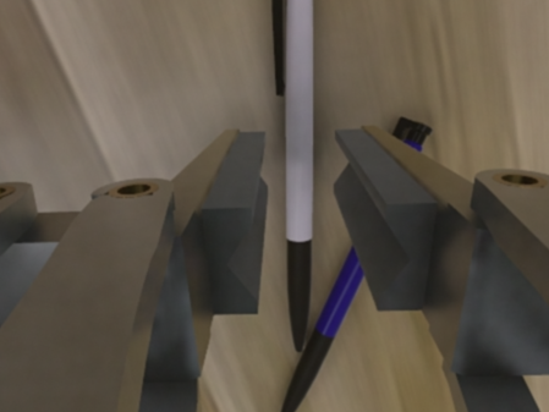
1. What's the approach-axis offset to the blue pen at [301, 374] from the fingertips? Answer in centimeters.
1.5 centimeters
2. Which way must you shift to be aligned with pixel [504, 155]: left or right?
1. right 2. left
1.
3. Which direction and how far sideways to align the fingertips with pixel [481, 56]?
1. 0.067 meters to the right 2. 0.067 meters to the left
1.
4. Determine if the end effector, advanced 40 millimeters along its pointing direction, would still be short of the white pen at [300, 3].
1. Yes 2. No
2.
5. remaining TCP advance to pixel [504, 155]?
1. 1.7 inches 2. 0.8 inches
1.
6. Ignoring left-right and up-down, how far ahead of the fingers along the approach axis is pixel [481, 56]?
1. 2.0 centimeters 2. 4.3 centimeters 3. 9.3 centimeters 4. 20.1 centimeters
2.
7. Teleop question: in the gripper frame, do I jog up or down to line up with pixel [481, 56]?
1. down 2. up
2.
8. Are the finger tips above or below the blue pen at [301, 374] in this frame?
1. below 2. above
2.
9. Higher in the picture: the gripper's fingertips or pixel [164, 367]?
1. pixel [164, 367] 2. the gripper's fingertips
2.
